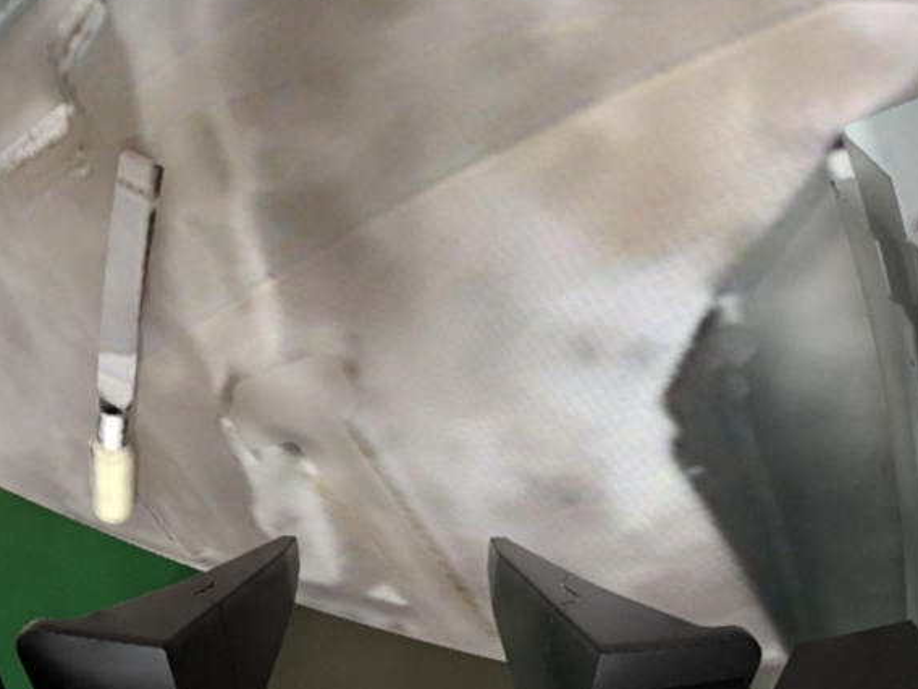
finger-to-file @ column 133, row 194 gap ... 0.171 meters
